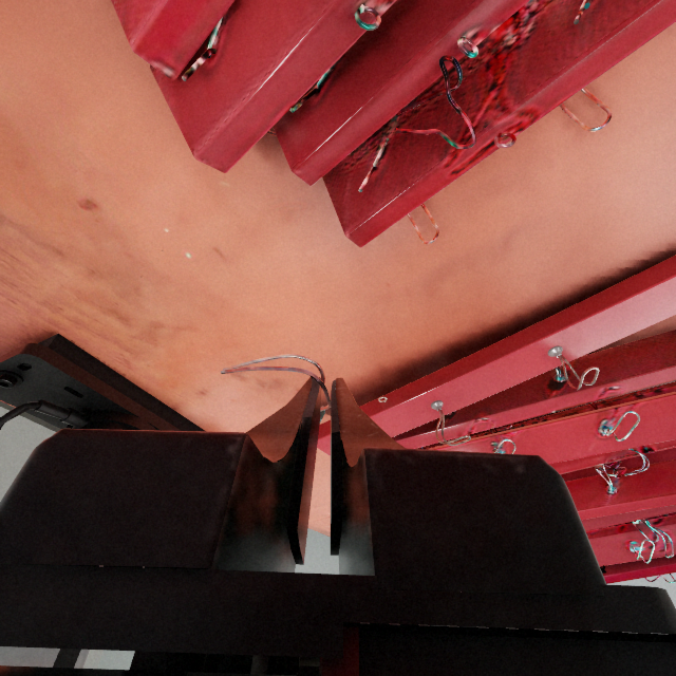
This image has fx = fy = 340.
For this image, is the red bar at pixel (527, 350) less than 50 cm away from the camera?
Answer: Yep.
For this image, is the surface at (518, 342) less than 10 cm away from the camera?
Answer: Nope.
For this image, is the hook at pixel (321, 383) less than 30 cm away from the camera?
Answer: Yep.
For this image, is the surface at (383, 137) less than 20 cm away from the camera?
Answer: Yep.
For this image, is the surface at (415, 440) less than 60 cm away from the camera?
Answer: Yep.
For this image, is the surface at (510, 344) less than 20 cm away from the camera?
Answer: Nope.
